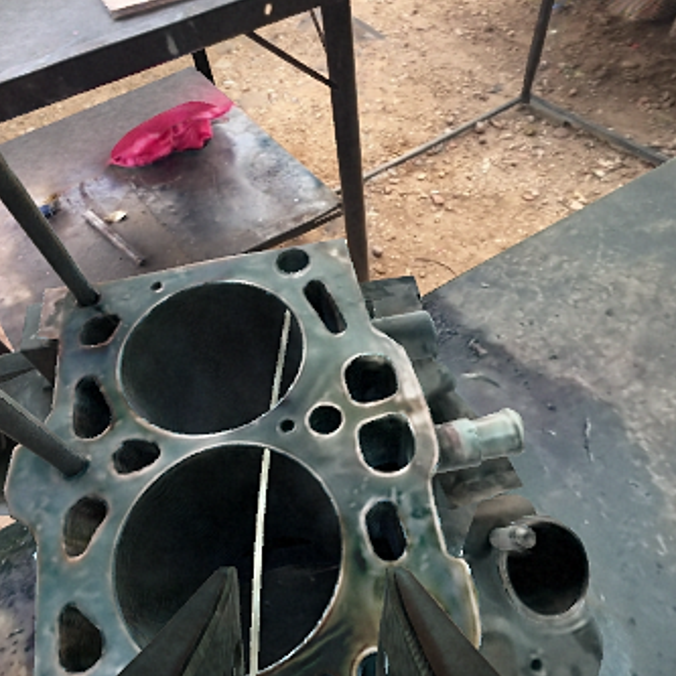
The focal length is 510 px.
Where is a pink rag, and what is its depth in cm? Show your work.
Location: (141, 143)
Opposite edges: (113, 147), (229, 116)
Span in the image = sqrt((229 - 113)**2 + (147 - 116)**2) = 120 px
Real span ~ 36.3 cm
Depth = focal length * real span / span in the image = 510 * 36.3 / 120 = 154.3 cm
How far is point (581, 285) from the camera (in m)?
0.524
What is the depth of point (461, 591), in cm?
15.6
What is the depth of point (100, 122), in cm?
162.7
